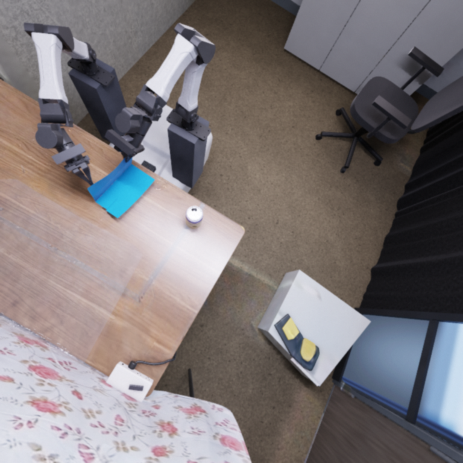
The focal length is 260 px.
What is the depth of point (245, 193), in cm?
210.0
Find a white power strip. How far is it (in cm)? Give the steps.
Location: (121, 376)
Edge pixels: (112, 371), (148, 391)
Size in the image = √((148 - 112)² + (391 - 371)²) = 41 px
True size ≈ 13.8 cm
Depth = focal length × true size / size in the image = 260 × 13.8 / 41 = 87.5 cm
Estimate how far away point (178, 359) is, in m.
1.726
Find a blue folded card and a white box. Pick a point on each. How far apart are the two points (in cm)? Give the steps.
Blue folded card: pixel (126, 182), depth ≈ 107.1 cm
White box: pixel (296, 310), depth ≈ 167.9 cm
Difference in the image plane ≈ 110.5 cm
Depth difference = 167.9 - 107.1 = 60.8 cm
Straight-line distance = √(difference in the image plane² + depth difference²) = √(110.5² + 60.8²) = 126.1 cm
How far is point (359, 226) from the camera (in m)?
2.201
